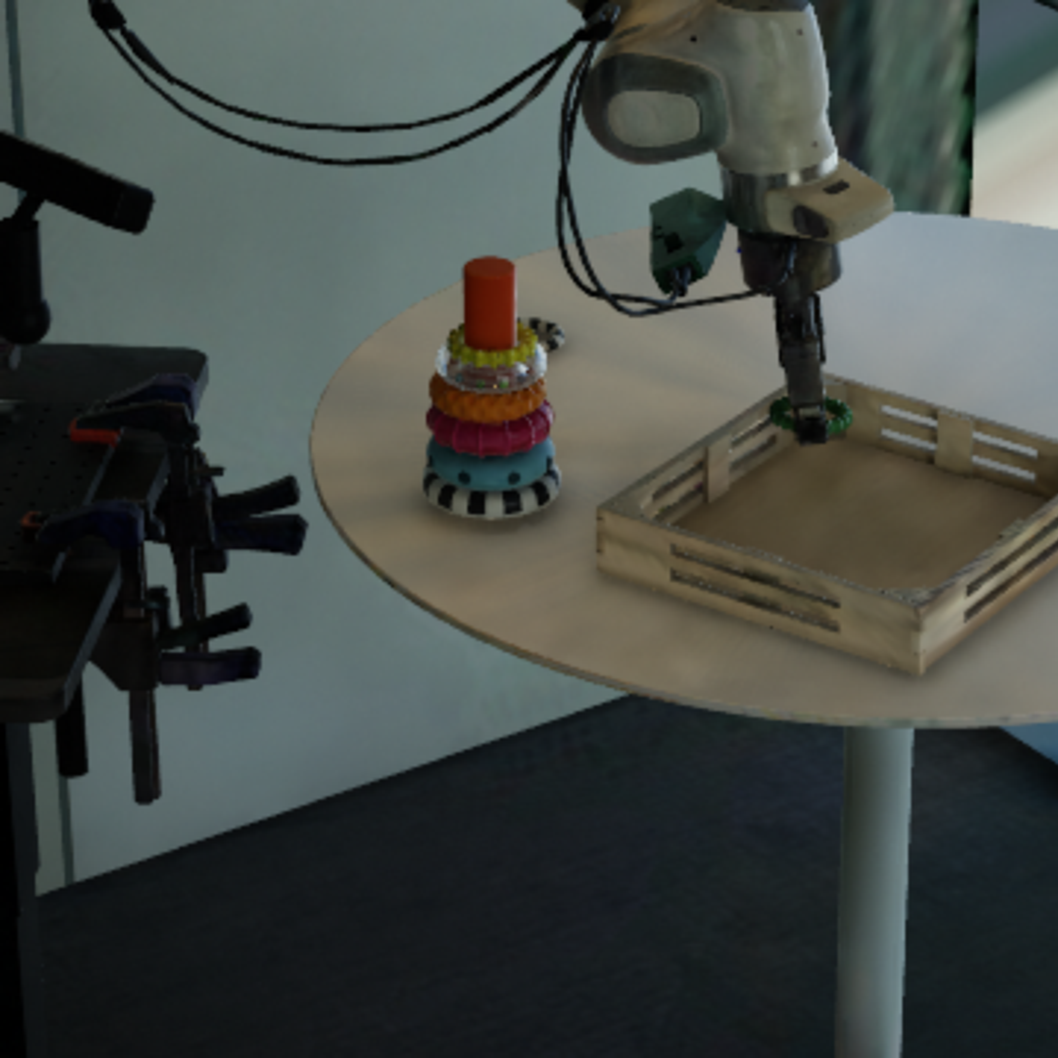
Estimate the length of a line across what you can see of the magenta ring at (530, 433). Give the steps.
True span ~ 9.1 cm
Edges: (429, 431), (548, 428)
Apparent span = sqrt((548 - 429)**2 + (431 - 428)**2) = 119 px
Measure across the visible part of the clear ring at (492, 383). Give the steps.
True span ~ 8.1 cm
Edges: (438, 370), (546, 366)
Apparent span = sqrt((546 - 438)**2 + (370 - 366)**2) = 108 px
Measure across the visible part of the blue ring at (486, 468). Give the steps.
True span ~ 9.3 cm
Edges: (429, 462), (551, 462)
Apparent span = 551 - 429 = 122 px
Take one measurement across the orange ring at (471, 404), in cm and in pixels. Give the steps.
True span ~ 8.6 cm
Edges: (429, 395), (543, 401)
Apparent span = sqrt((543 - 429)**2 + (401 - 395)**2) = 114 px
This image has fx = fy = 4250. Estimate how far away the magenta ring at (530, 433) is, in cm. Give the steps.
Distance from the camera = focal length * true span / apparent span = 4250 * 9.1 / 119 = 325.0 cm
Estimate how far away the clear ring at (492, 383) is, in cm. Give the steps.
Distance from the camera = focal length * true span / apparent span = 4250 * 8.1 / 108 = 318.8 cm
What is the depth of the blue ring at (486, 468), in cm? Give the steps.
Distance from the camera = focal length * true span / apparent span = 4250 * 9.3 / 122 = 324.0 cm
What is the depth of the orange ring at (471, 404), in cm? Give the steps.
Distance from the camera = focal length * true span / apparent span = 4250 * 8.6 / 114 = 320.6 cm
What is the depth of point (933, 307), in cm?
363.9
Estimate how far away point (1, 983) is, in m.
3.543
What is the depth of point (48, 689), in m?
3.094
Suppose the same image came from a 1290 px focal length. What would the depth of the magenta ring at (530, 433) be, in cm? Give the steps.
Distance from the camera = focal length * true span / apparent span = 1290 * 9.1 / 119 = 98.6 cm
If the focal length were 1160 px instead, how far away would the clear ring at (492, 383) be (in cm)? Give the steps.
Distance from the camera = focal length * true span / apparent span = 1160 * 8.1 / 108 = 87.0 cm
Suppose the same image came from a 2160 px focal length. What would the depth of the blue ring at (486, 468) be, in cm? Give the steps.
Distance from the camera = focal length * true span / apparent span = 2160 * 9.3 / 122 = 164.7 cm
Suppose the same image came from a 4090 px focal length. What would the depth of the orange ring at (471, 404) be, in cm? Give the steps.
Distance from the camera = focal length * true span / apparent span = 4090 * 8.6 / 114 = 308.5 cm
